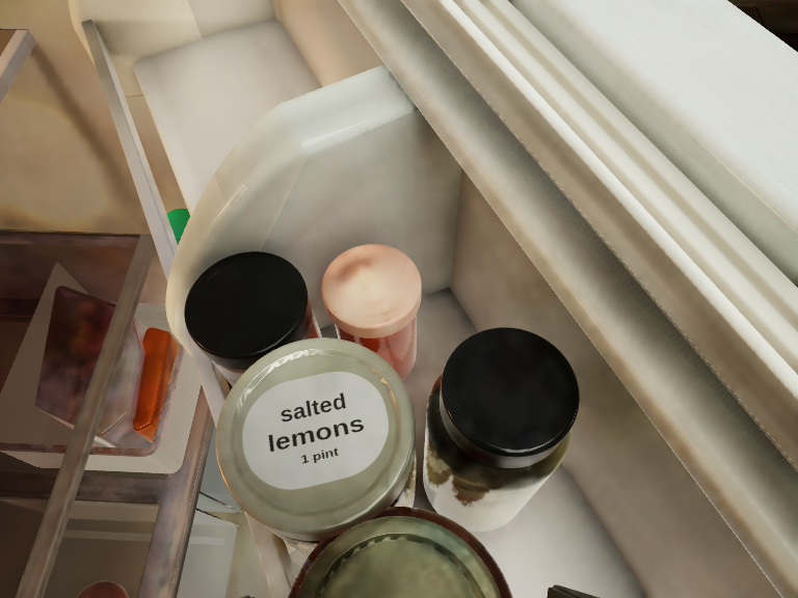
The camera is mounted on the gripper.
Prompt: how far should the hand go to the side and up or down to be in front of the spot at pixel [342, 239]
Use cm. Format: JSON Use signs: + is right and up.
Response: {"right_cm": -2.3, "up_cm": 5.7}

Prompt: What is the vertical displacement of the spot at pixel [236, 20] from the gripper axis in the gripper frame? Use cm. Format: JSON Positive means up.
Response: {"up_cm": 16.6}

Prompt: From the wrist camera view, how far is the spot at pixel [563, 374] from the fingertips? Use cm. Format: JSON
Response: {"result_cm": 7.8}

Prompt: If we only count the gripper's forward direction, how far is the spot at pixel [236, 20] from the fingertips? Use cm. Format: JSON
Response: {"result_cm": 39.8}

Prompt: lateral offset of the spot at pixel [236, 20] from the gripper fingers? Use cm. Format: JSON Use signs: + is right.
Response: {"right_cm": -12.1}

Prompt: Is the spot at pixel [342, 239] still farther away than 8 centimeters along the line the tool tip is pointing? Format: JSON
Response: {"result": true}

